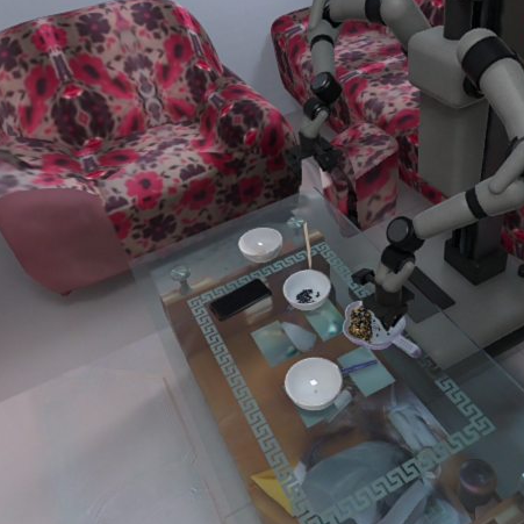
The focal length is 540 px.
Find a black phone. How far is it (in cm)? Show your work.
Pixel: (219, 307)
Opposite edges: (213, 313), (265, 285)
Apparent span = sqrt((265 - 213)^2 + (313 - 285)^2) = 59 px
Real span: about 15.7 cm
Distance from the camera = focal length * real span / apparent span = 540 * 15.7 / 59 = 143.7 cm
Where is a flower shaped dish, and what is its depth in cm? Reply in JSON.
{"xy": [404, 343], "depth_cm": 122.2}
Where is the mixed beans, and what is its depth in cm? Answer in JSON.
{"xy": [360, 320], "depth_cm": 129.7}
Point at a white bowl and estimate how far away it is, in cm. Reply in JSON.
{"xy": [329, 377], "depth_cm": 118.3}
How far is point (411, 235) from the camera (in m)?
1.070
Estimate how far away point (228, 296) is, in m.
1.423
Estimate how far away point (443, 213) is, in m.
1.029
